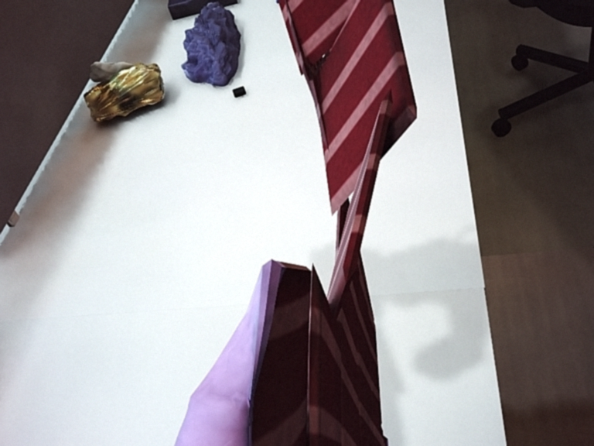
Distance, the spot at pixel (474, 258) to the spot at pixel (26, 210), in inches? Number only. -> 27.4
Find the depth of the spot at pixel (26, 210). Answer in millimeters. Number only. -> 1013
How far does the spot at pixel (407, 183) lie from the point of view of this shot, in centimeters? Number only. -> 85.4
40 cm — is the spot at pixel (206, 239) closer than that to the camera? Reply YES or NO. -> NO
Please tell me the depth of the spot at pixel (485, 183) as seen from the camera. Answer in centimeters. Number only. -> 187.2
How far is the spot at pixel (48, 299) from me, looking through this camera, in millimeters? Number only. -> 858
